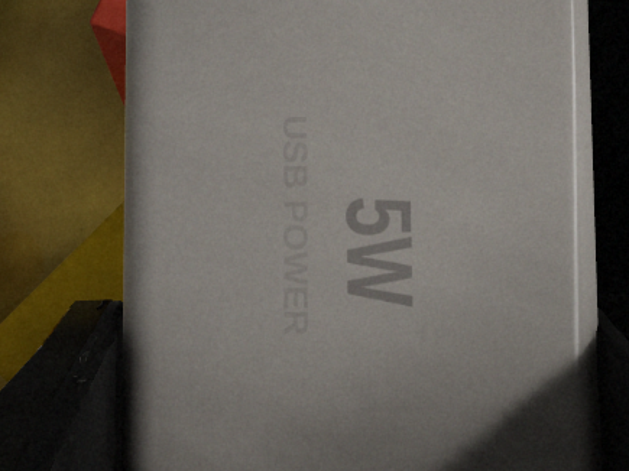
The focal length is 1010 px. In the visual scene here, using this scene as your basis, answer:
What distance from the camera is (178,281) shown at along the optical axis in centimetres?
9.1

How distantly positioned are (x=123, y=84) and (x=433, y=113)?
0.327ft

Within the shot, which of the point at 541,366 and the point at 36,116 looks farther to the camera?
the point at 36,116

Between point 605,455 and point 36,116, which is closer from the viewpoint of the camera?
point 605,455

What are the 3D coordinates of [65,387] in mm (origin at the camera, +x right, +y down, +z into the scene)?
(-20, 12, 82)

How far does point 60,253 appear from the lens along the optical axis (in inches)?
7.35

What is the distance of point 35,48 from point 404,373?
0.132 meters

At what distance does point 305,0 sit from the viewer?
0.094m

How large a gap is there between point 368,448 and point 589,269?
2.6cm

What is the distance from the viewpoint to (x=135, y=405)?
91 mm

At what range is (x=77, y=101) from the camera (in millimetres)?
194

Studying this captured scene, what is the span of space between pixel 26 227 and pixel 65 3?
0.152ft

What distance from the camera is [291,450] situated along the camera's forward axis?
91 millimetres

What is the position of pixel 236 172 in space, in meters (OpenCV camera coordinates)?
(-0.007, -0.006, 0.092)

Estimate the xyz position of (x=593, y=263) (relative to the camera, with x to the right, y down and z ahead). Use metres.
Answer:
(0.026, 0.003, 0.095)

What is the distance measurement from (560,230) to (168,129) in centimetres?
3.7

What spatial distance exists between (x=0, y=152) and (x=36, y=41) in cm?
2.4

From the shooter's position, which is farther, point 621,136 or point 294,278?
point 621,136

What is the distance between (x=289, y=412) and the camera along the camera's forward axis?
0.298 ft

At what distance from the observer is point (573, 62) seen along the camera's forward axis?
0.312ft

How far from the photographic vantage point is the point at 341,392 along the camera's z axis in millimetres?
91
